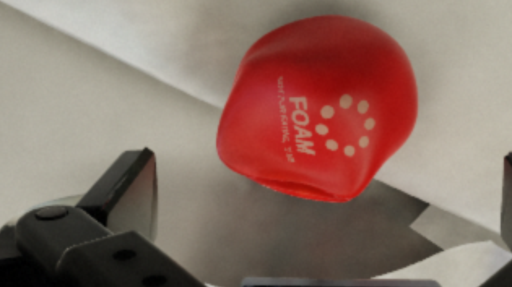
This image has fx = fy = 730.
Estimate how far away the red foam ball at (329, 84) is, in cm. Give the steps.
Real size ≈ 5.6 cm
Edges: (291, 196), (353, 18)
Apparent size = √((353 - 291)² + (196 - 18)²) = 188 px
Distance = focal length × real size / apparent size = 730 × 5.6 / 188 = 21.7 cm
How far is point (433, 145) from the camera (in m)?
0.240
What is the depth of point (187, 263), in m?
0.263
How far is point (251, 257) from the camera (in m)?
0.263
